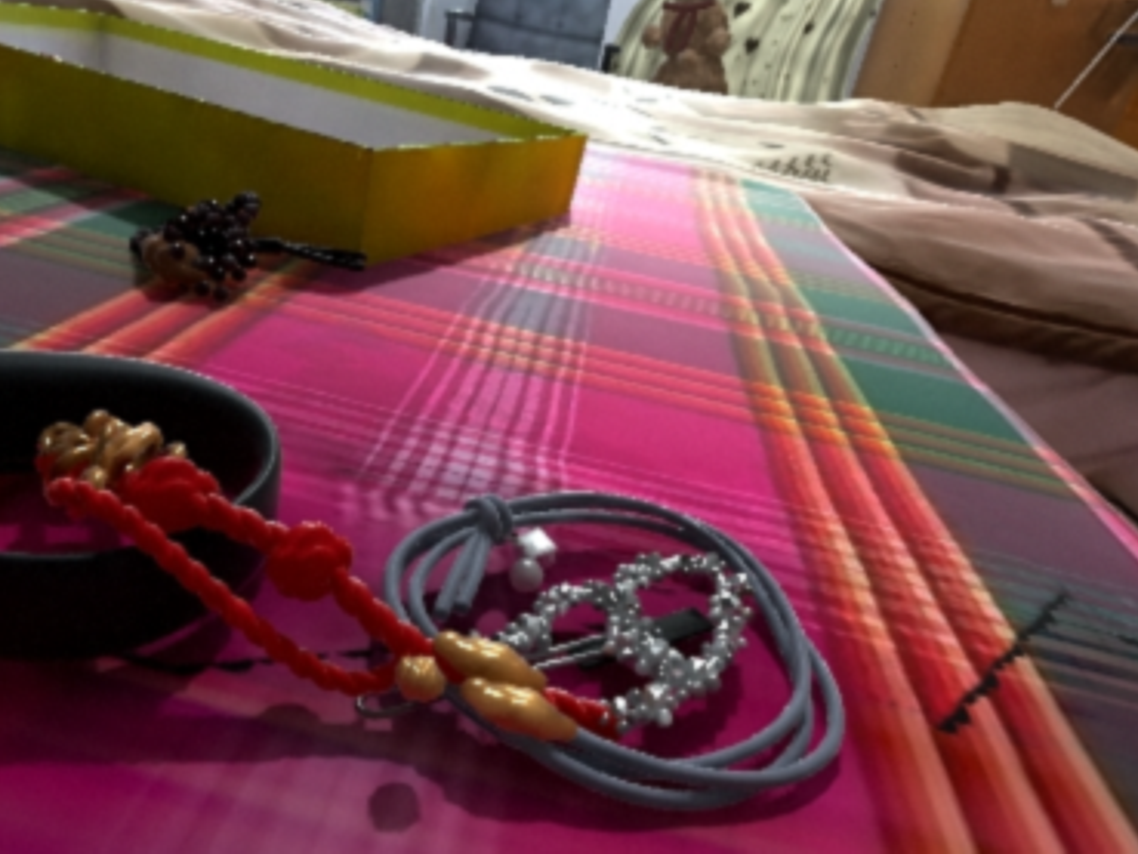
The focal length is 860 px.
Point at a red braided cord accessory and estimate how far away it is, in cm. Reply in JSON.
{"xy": [78, 460], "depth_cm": 10.0}
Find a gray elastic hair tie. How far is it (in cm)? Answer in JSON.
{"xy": [448, 534], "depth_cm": 11.7}
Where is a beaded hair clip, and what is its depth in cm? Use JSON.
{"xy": [646, 639], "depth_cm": 10.8}
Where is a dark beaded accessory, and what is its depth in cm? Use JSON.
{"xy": [189, 235], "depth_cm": 21.2}
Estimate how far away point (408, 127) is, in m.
0.394
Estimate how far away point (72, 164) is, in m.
0.283
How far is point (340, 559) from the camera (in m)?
0.094
